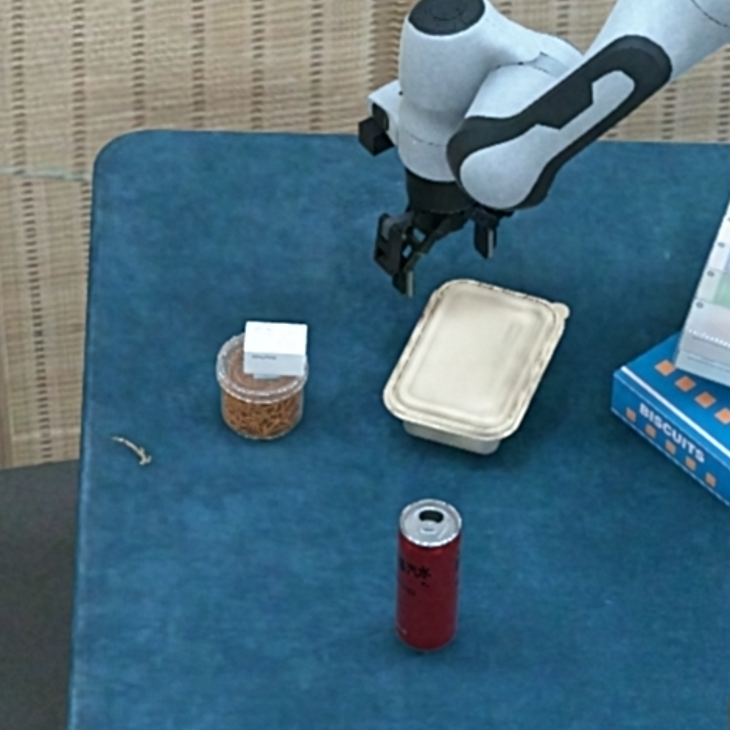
- The point at column 501, row 336 or the point at column 33, row 698: which one is farther away from the camera? Tell me briefly.
- My answer is the point at column 33, row 698.
- Estimate depth: the red soda can at column 439, row 579. Tell me briefly.
- 4.09 meters, roughly.
- How far off is the clear jar at column 266, row 416 from the red soda can at column 439, row 579? Tell me briefly.
- Around 0.31 meters, point to point.
